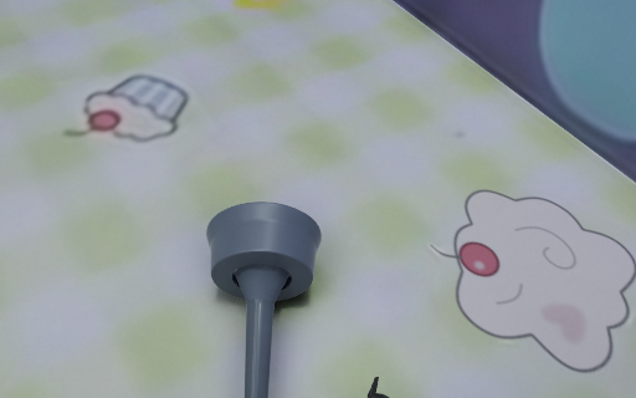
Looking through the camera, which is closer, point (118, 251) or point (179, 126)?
point (118, 251)

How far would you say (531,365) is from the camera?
15.3 cm

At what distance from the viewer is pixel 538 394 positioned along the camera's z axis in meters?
0.147

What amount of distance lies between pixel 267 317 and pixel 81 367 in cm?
5.7

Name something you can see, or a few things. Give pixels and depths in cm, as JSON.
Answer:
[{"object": "grey coupler ring", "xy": [262, 239], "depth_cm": 13.0}]

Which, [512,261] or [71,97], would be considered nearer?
[512,261]

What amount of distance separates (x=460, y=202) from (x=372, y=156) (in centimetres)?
3.9

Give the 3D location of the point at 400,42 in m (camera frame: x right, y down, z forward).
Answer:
(0.041, -0.078, 0.255)

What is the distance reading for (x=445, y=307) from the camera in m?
0.161

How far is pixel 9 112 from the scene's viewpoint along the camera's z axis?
191 millimetres

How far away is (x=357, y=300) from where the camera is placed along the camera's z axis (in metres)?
0.158

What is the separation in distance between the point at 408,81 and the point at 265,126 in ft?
0.248

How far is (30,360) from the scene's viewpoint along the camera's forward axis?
0.428 ft

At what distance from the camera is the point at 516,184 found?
20.1cm

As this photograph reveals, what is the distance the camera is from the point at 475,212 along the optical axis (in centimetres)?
18.9

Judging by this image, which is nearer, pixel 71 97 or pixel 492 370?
pixel 492 370

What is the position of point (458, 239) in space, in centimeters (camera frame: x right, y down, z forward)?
(5.1, 1.5, 18.0)

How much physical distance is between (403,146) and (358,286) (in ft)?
0.237
